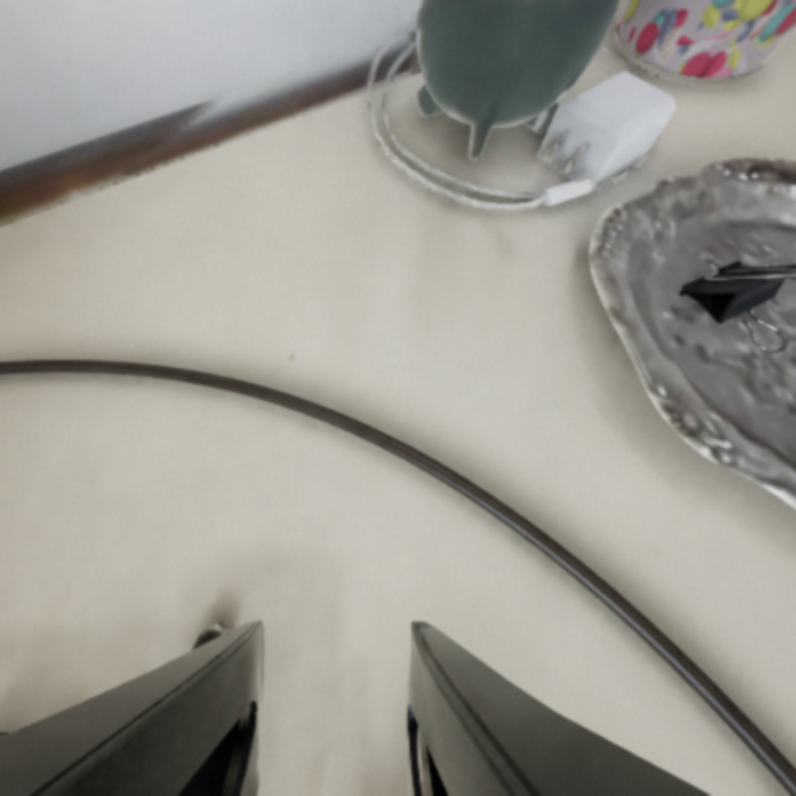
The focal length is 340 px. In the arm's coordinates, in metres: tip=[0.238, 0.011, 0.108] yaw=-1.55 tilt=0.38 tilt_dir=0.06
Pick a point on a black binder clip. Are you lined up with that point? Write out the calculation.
Black binder clip: pixel (730, 287)
Going straight down, the gripper lands at: (347, 604)
Error right in the picture ≈ 0.154 m
Error up in the picture ≈ 0.115 m
Picture right, in the arm's axes = (cos(yaw), sin(yaw)) = (cos(-1.55), sin(-1.55)) = (0.021, -1.000)
Picture up, in the arm's axes = (-sin(yaw), cos(yaw)) = (1.000, 0.021)
Move = error right × picture right + error up × picture up = 0.154 × (0.021, -1.000) + 0.115 × (1.000, 0.021) = (0.118, -0.152) m
New position = tip + move = (0.238, 0.011) + (0.118, -0.152) = (0.356, -0.141) m
Length of the move = √(0.118² + (-0.152)²) = 0.192 m
Lined up (within 0.02 m)? 0.192 ≥ 0.02, so no
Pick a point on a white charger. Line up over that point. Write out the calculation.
White charger: pixel (591, 138)
Going straight down, the gripper lands at: (347, 604)
Error right in the picture ≈ 0.120 m
Error up in the picture ≈ 0.206 m
Picture right, in the arm's axes = (cos(yaw), sin(yaw)) = (cos(-1.55), sin(-1.55)) = (0.021, -1.000)
Picture up, in the arm's axes = (-sin(yaw), cos(yaw)) = (1.000, 0.021)
Move = error right × picture right + error up × picture up = 0.120 × (0.021, -1.000) + 0.206 × (1.000, 0.021) = (0.209, -0.116) m
New position = tip + move = (0.238, 0.011) + (0.209, -0.116) = (0.447, -0.105) m
Length of the move = √(0.209² + (-0.116)²) = 0.239 m
Lined up before moving (within 0.02 m)? 0.239 ≥ 0.02, so no
